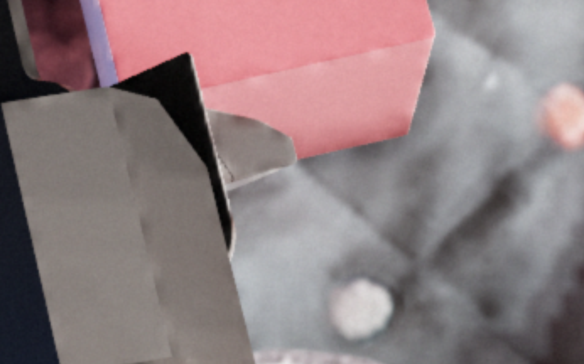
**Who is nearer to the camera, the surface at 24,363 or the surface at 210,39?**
the surface at 24,363

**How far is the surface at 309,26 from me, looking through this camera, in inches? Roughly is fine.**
17 inches

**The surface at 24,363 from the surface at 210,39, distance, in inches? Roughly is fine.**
5 inches

